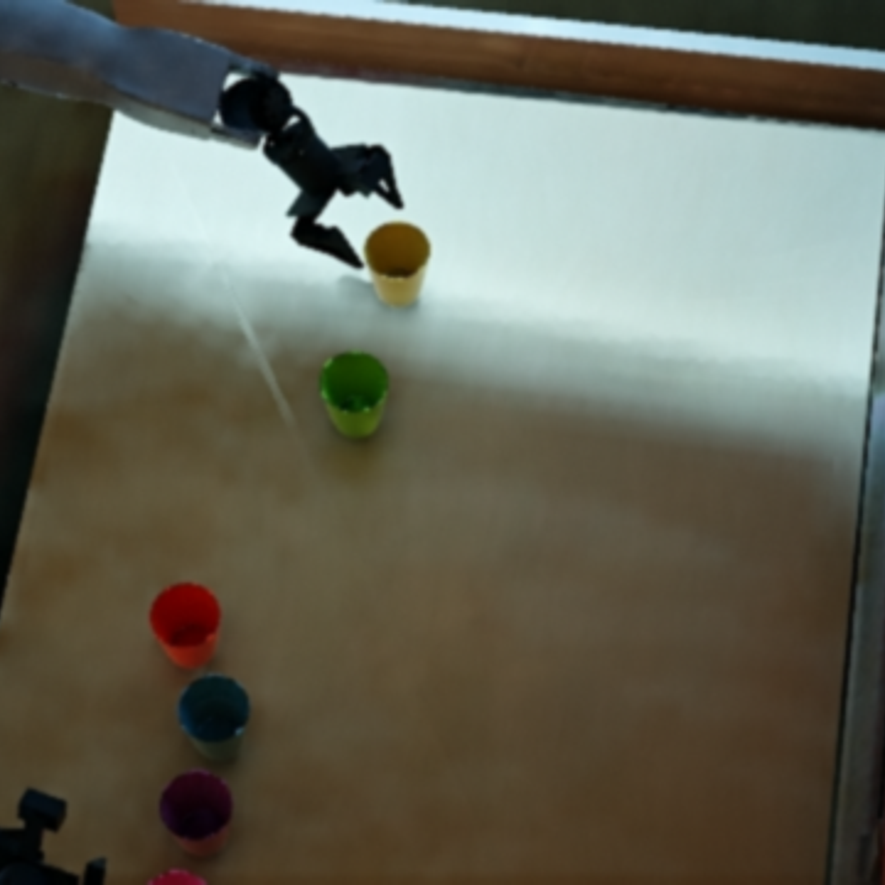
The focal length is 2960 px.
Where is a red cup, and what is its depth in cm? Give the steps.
Location: (173, 610)
Endpoints: (185, 583), (185, 668)
Size in the image = 668 - 583 = 85 px
True size ≈ 9.4 cm
Depth = focal length · true size / size in the image = 2960 · 9.4 / 85 = 327.3 cm
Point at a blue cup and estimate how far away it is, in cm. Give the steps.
Location: (224, 701)
Endpoints: (213, 676), (213, 759)
Size in the image = 759 - 676 = 83 px
True size ≈ 8.9 cm
Depth = focal length · true size / size in the image = 2960 · 8.9 / 83 = 317.4 cm
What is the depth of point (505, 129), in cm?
354.3
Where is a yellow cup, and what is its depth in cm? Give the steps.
Location: (397, 261)
Endpoints: (397, 221), (397, 307)
Size in the image = 307 - 221 = 86 px
True size ≈ 10.0 cm
Depth = focal length · true size / size in the image = 2960 · 10.0 / 86 = 344.2 cm
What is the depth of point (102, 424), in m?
3.406
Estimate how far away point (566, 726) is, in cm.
319.6
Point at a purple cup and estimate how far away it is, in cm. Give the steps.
Location: (200, 834)
Endpoints: (196, 771), (196, 854)
Size in the image = 854 - 771 = 83 px
True size ≈ 8.7 cm
Depth = focal length · true size / size in the image = 2960 · 8.7 / 83 = 310.3 cm
